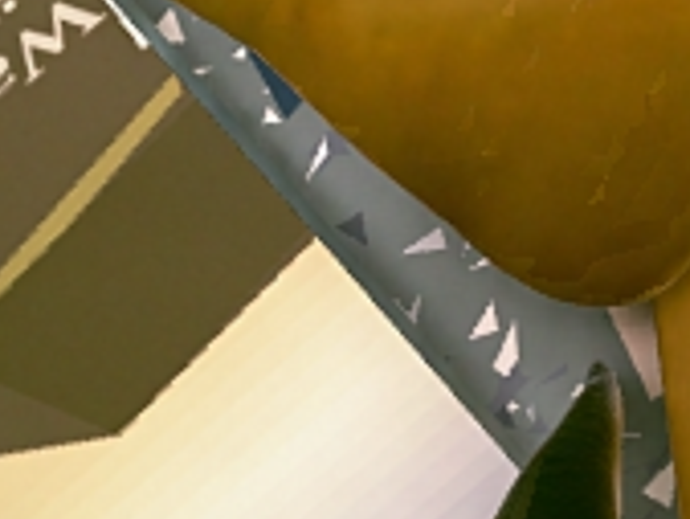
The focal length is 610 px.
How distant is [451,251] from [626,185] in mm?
60

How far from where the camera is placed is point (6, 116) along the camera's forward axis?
192mm

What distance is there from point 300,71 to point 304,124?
0.120 feet

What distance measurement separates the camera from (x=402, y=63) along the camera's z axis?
0.128 m

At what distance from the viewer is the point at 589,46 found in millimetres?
112

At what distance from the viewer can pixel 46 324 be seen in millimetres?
197

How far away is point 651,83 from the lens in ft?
0.357

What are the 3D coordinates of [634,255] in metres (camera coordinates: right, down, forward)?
(0.060, 0.000, 0.117)

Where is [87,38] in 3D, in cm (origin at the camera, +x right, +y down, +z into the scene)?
(-5.8, -5.8, 18.0)

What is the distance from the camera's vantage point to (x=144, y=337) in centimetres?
18.8

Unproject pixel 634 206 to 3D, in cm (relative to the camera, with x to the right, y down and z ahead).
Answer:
(6.0, -1.0, 11.5)

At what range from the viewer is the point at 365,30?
0.426 ft

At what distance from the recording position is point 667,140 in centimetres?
11.0

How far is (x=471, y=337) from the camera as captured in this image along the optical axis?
0.168 m

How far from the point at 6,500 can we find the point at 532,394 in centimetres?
13.5
